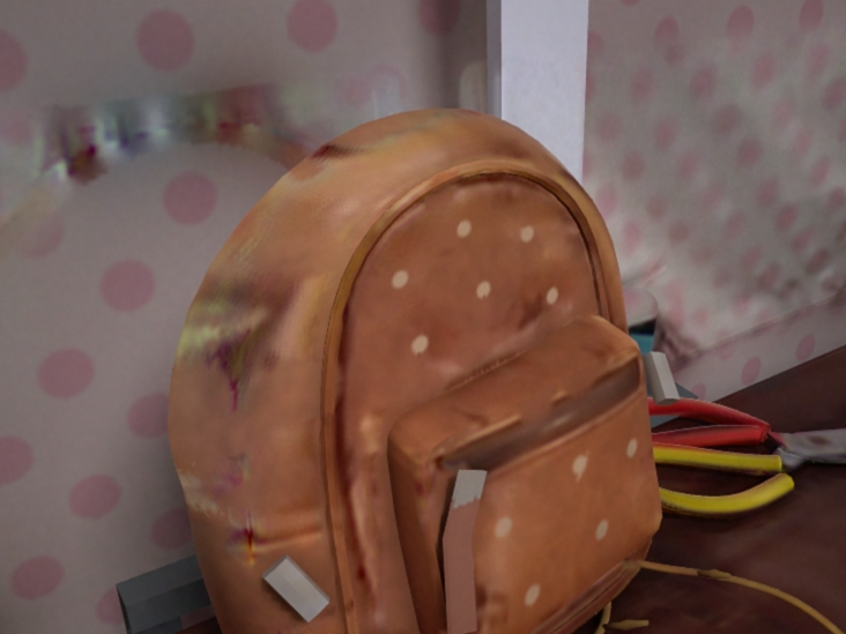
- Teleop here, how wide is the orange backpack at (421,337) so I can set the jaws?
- 21.0 cm
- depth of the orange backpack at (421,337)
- 34.0 cm
